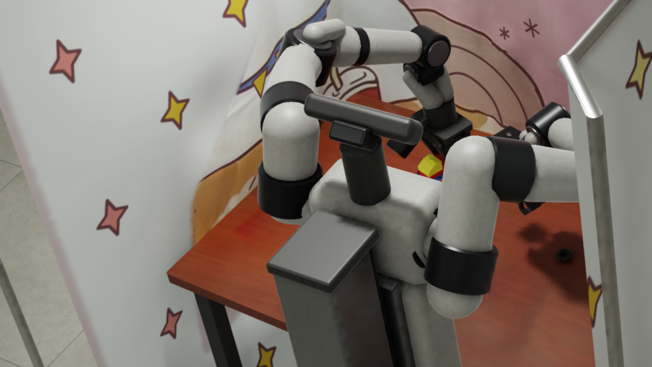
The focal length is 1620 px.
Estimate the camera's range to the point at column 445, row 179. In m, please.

2.22 m

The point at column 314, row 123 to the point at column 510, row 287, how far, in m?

0.64 m

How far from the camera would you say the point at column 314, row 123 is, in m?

2.33 m

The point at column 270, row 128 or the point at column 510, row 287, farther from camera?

the point at column 510, row 287

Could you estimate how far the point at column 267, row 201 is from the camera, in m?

2.39 m

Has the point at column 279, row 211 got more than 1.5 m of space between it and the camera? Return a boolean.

true

